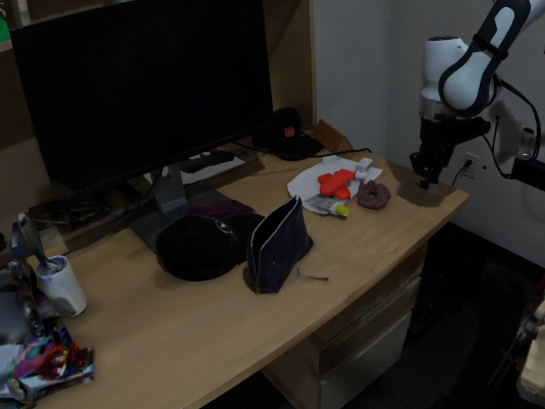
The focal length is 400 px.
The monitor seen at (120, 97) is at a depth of 28.0 inches.
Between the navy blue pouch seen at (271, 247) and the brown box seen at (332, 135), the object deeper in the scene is the brown box.
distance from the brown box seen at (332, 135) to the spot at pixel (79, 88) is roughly 30.0 inches
